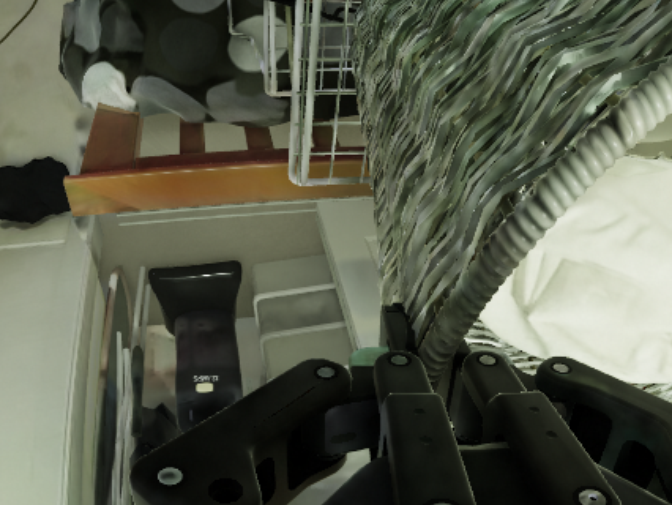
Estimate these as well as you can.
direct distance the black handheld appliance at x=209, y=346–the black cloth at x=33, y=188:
90.5 cm
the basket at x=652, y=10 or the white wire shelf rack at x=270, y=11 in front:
The basket
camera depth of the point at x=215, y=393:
185.4 cm
